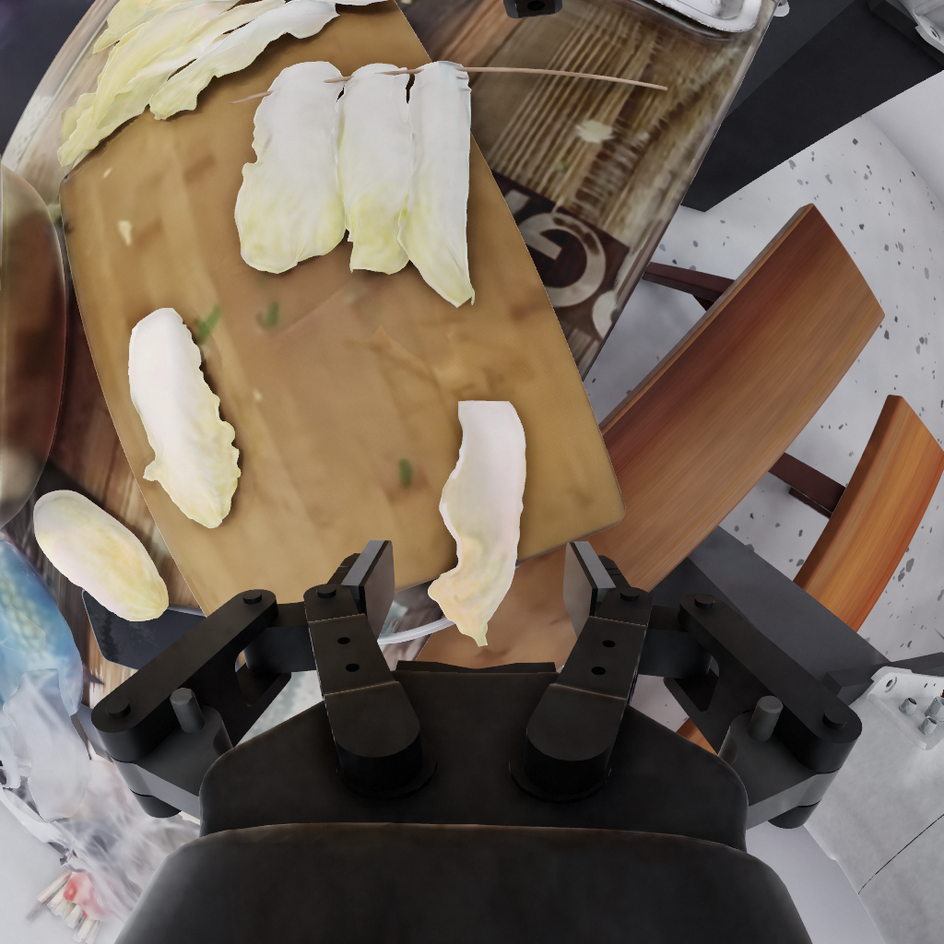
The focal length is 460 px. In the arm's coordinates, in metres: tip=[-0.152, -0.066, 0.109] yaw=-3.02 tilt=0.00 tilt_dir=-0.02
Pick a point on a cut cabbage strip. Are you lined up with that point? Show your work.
Cut cabbage strip: pixel (492, 476)
Where the gripper would land: (480, 509)
Error right in the picture ≈ 0.006 m
Error up in the picture ≈ 0.017 m
Picture right, in the arm's axes = (cos(yaw), sin(yaw)) = (cos(-3.02), sin(-3.02)) = (-0.993, -0.121)
Picture up, in the arm's axes = (-sin(yaw), cos(yaw)) = (0.121, -0.993)
Move = error right · picture right + error up · picture up = 0.006 · (-0.993, -0.121) + 0.017 · (0.121, -0.993) = (-0.004, -0.018) m
Target = tip + move = (-0.152, -0.066) + (-0.004, -0.018) = (-0.156, -0.084) m
Distance to move = √((-0.004)² + (-0.018)²) = 0.018 m
Lined up (within 0.02 m)? 0.018 < 0.02, so yes
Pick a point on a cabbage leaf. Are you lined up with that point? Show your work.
Cabbage leaf: pixel (391, 179)
Where the gripper would land: (480, 509)
Error right in the picture ≈ -0.039 m
Error up in the picture ≈ 0.154 m
Picture right, in the arm's axes = (cos(yaw), sin(yaw)) = (cos(-3.02), sin(-3.02)) = (-0.993, -0.121)
Picture up, in the arm's axes = (-sin(yaw), cos(yaw)) = (0.121, -0.993)
Move = error right · picture right + error up · picture up = -0.039 · (-0.993, -0.121) + 0.154 · (0.121, -0.993) = (0.057, -0.148) m
Target = tip + move = (-0.152, -0.066) + (0.057, -0.148) = (-0.095, -0.214) m
Distance to move = √(0.057² + (-0.148)²) = 0.159 m
Lined up (within 0.02 m)? 0.159 ≥ 0.02, so no
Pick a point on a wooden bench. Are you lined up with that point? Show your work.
Wooden bench: pixel (678, 488)
Where the gripper would land: (480, 509)
Error right in the picture ≈ 0.238 m
Error up in the picture ≈ -0.069 m (measured in the arm's xy plane; from this camera angle, the point appears above the landing spot)
Picture right, in the arm's axes = (cos(yaw), sin(yaw)) = (cos(-3.02), sin(-3.02)) = (-0.993, -0.121)
Picture up, in the arm's axes = (-sin(yaw), cos(yaw)) = (0.121, -0.993)
Move = error right · picture right + error up · picture up = 0.238 · (-0.993, -0.121) + (-0.069) · (0.121, -0.993) = (-0.245, 0.040) m
Target = tip + move = (-0.152, -0.066) + (-0.245, 0.040) = (-0.397, -0.026) m
Distance to move = √((-0.245)² + 0.040²) = 0.248 m
Lined up (within 0.02 m)? 0.248 ≥ 0.02, so no
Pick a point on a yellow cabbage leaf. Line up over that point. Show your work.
Yellow cabbage leaf: pixel (105, 98)
Where the gripper would land: (480, 509)
Error right in the picture ≈ -0.232 m
Error up in the picture ≈ 0.261 m
Picture right, in the arm's axes = (cos(yaw), sin(yaw)) = (cos(-3.02), sin(-3.02)) = (-0.993, -0.121)
Picture up, in the arm's axes = (-sin(yaw), cos(yaw)) = (0.121, -0.993)
Move = error right · picture right + error up · picture up = -0.232 · (-0.993, -0.121) + 0.261 · (0.121, -0.993) = (0.262, -0.231) m
Target = tip + move = (-0.152, -0.066) + (0.262, -0.231) = (0.110, -0.297) m
Distance to move = √(0.262² + (-0.231)²) = 0.349 m
Lined up to begin with (within 0.02 m)? 0.349 ≥ 0.02, so no
